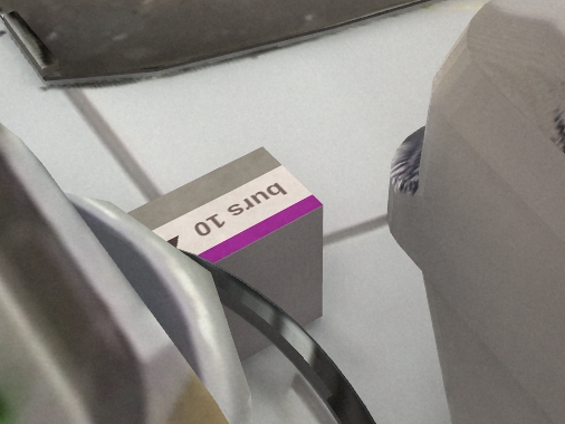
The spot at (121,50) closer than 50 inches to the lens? yes
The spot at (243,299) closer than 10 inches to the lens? no
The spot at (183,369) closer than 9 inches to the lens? no
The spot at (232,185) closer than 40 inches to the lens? yes
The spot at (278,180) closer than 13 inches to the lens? no
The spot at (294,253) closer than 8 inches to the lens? no
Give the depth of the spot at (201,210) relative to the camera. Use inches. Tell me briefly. It's 18.3 inches away.
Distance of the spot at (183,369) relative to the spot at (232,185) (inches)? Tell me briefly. Straight line: 5.4 inches.
